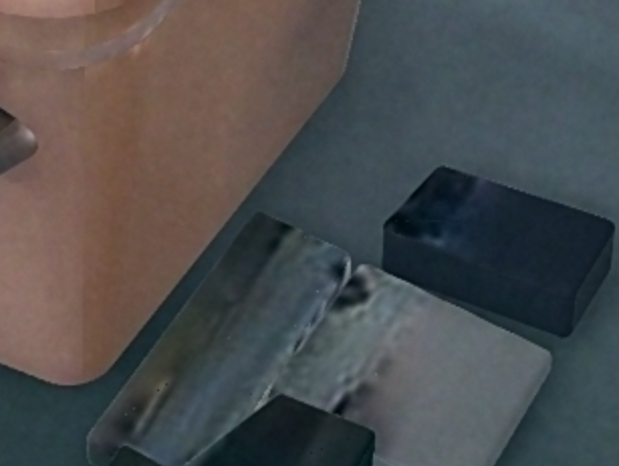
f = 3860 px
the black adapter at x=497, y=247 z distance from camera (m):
1.5
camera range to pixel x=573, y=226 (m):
1.5
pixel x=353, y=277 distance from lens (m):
1.5
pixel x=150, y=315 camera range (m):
1.5
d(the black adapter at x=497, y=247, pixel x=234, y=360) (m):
0.1
